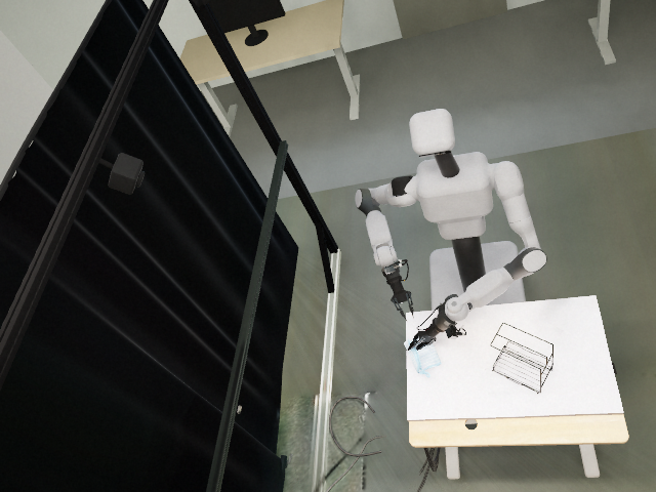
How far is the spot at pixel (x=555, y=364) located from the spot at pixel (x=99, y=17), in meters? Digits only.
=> 2.22
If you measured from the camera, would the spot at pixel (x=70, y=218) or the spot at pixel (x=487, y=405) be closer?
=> spot at pixel (x=70, y=218)
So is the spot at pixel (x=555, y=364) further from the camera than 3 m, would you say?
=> no
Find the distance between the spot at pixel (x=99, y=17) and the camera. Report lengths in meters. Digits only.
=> 2.05
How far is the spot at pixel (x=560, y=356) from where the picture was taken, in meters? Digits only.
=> 2.16
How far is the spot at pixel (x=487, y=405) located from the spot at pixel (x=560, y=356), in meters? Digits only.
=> 0.35
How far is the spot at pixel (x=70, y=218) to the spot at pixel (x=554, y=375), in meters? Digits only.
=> 1.81
